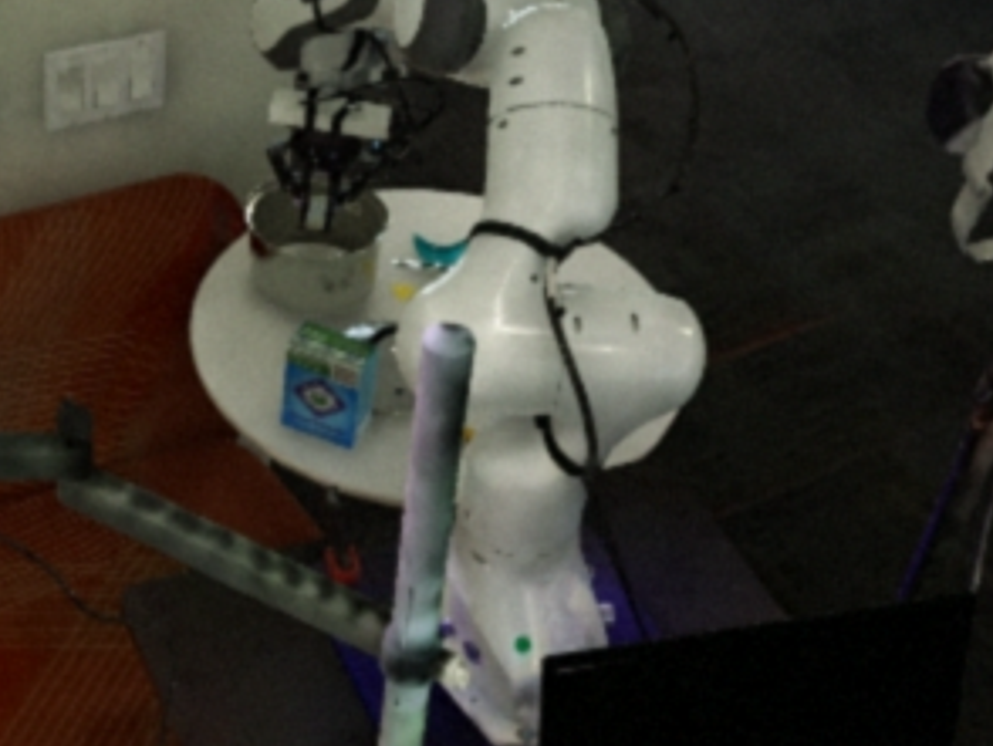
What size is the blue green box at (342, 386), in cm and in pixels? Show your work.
Actual size ≈ 10.2 cm
Edges: (284, 379), (374, 390)
Size in the image = sqrt((374 - 284)^2 + (390 - 379)^2) = 91 px
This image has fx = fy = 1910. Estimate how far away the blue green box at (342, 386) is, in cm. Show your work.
Distance from the camera = focal length * actual size / size in the image = 1910 * 10.2 / 91 = 214.1 cm
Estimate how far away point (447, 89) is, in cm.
411.5
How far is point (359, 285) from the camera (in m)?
2.337
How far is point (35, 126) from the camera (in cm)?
236.3
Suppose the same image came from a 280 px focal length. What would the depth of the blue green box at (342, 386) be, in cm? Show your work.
Distance from the camera = focal length * actual size / size in the image = 280 * 10.2 / 91 = 31.4 cm
